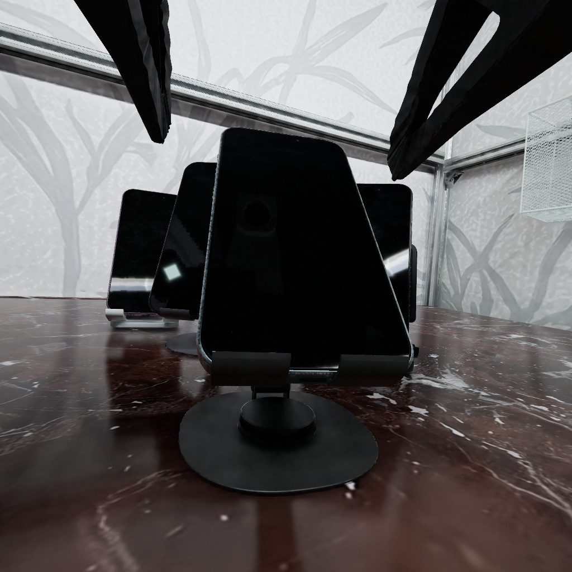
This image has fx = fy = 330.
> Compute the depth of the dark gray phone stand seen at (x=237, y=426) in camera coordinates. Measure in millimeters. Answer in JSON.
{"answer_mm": 143}
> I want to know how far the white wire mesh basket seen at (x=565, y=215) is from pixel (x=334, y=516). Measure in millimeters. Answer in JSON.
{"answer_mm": 681}
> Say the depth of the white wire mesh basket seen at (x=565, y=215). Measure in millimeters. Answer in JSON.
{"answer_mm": 557}
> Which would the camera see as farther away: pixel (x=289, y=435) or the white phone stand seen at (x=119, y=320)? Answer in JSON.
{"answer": "white phone stand seen at (x=119, y=320)"}
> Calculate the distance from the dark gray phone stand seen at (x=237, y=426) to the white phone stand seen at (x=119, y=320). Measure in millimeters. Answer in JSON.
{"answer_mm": 229}
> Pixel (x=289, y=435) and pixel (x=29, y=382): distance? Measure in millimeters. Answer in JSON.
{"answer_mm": 151}
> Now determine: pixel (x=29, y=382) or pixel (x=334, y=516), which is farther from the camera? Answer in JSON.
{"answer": "pixel (x=29, y=382)"}
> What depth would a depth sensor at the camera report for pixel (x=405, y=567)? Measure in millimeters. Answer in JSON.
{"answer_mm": 82}
